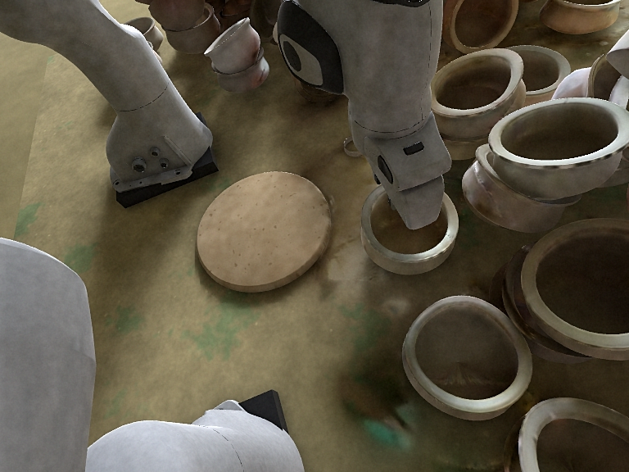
- how far is it the round tan disc at (x=258, y=254) to the round container at (x=443, y=359)
[A] 184 mm
[B] 306 mm
[C] 111 mm
[D] 508 mm
- B
- Would you say the round container at (x=443, y=359) or the round tan disc at (x=258, y=254) is farther from the camera?
[A] the round tan disc
[B] the round container
- A
- The rounded container at (x=244, y=79) — depth?
[A] 276 mm
[B] 542 mm
[C] 387 mm
[D] 760 mm
- D
- Could you estimate how far point (x=227, y=230) is from the camera?
[A] 4974 mm
[B] 586 mm
[C] 2439 mm
[D] 1196 mm
- B
- Camera distance of point (x=325, y=41)?
[A] 224 mm
[B] 315 mm
- B
- Work out whether point (x=192, y=463) or point (x=571, y=315) is the more distant one.
[A] point (x=571, y=315)
[B] point (x=192, y=463)
- A
- So how far away from us is point (x=409, y=185) in this picture?
[A] 177 mm
[B] 361 mm
[C] 253 mm
- B
- is point (x=300, y=190) further away than 450 mm from cam
[A] Yes
[B] No
- A
